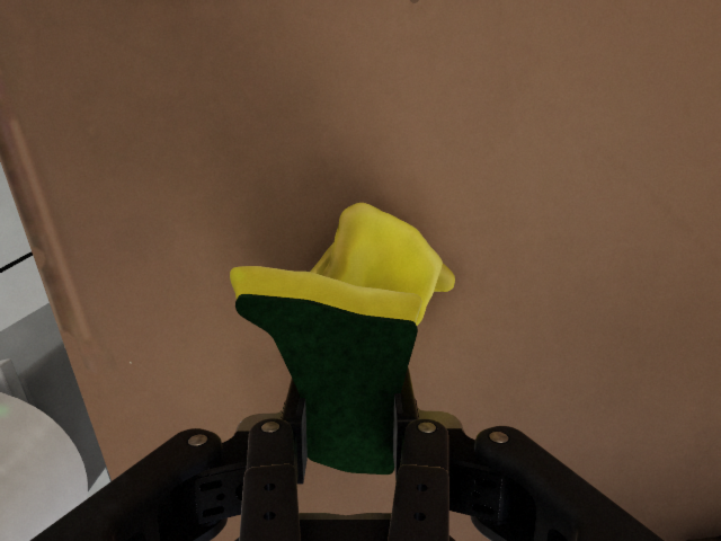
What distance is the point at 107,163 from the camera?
256mm

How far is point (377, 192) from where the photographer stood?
10.14 inches

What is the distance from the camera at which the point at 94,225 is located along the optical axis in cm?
26.5

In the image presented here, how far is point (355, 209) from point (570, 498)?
0.123m

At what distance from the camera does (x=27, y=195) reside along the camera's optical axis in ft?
0.857

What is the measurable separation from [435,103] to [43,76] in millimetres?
177

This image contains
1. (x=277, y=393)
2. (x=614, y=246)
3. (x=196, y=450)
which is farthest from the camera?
(x=277, y=393)

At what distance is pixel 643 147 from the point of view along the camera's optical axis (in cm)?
25.0

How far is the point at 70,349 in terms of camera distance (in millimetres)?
282

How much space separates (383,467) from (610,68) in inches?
7.67

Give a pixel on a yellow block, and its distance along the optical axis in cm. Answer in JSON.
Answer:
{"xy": [340, 349], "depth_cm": 16.6}

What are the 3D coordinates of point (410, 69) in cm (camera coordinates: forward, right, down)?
(24.3, 2.2, -8.9)

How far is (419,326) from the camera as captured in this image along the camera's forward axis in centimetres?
27.5

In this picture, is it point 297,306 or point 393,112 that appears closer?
point 297,306

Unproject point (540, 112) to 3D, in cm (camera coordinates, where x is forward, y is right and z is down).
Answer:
(24.7, 8.1, -7.1)

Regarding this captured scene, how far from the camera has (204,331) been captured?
27.8 cm

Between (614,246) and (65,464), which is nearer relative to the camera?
(614,246)

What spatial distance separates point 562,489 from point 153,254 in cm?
21.4
